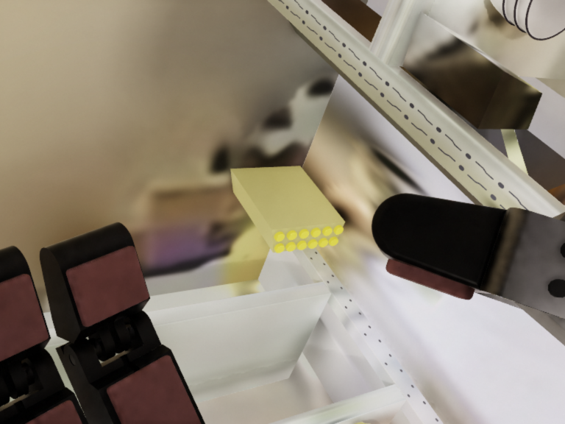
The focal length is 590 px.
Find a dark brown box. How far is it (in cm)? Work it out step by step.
Location: (502, 98)
Edge pixels: (410, 40), (529, 125)
Size in pixels = √((529 − 410)² + (125 − 40)²) = 146 px
Real size ≈ 19.9 cm
Depth = focal length × real size / size in pixels = 590 × 19.9 / 146 = 80.4 cm
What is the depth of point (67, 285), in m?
0.18
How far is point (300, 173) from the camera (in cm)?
194.3
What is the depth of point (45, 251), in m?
0.18
